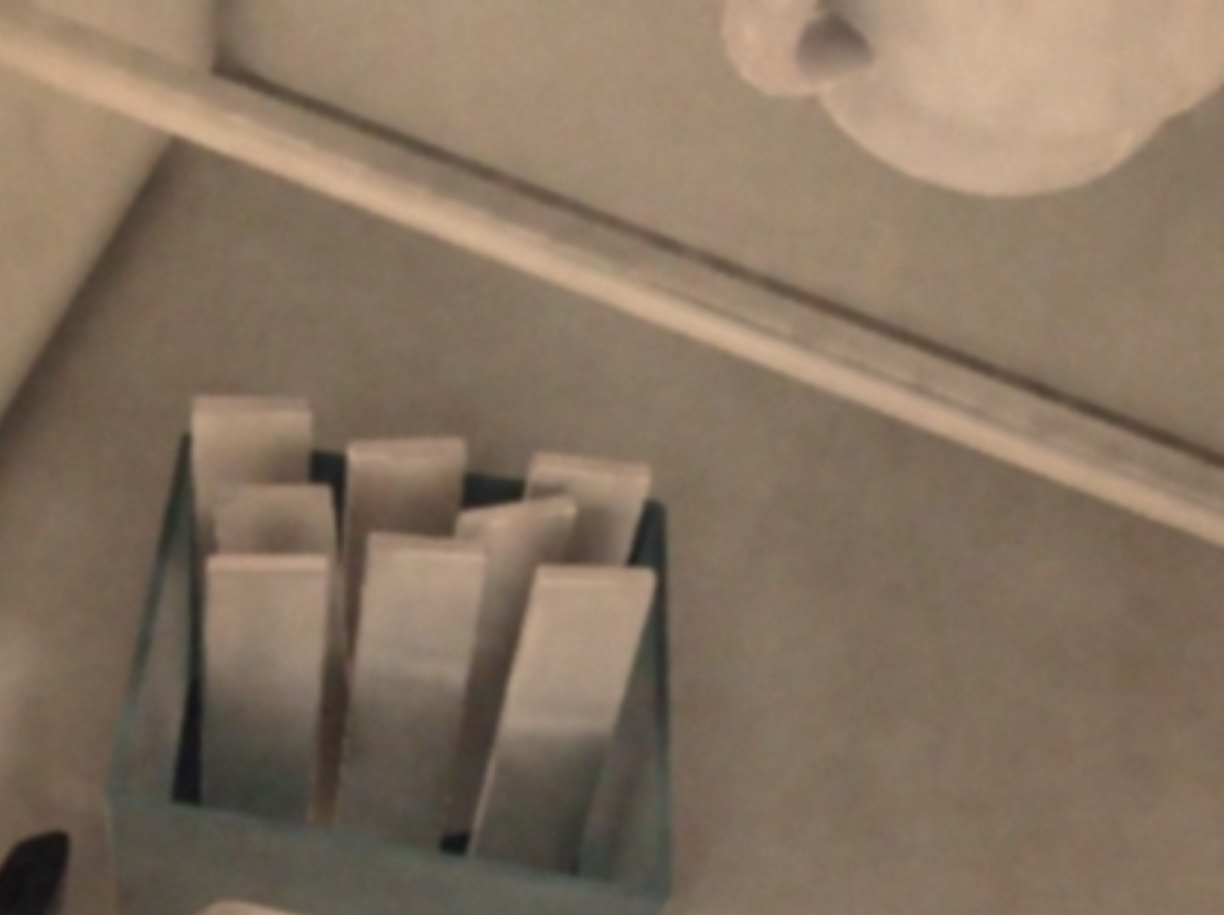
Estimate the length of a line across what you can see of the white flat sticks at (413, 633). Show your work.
Actual size ≈ 6.4 cm
Edges: (198, 594), (627, 673)
Size in the image = √((627 − 198)² + (673 − 594)²) = 436 px
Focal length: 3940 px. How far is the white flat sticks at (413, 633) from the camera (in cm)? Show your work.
Distance = focal length × actual size ÷ size in the image = 3940 × 6.4 ÷ 436 = 57.8 cm
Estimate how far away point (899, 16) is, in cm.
49.7
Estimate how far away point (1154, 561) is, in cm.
69.6
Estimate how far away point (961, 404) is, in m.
0.52
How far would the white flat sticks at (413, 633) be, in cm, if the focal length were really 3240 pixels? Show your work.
Distance = focal length × actual size ÷ size in the image = 3240 × 6.4 ÷ 436 = 47.6 cm
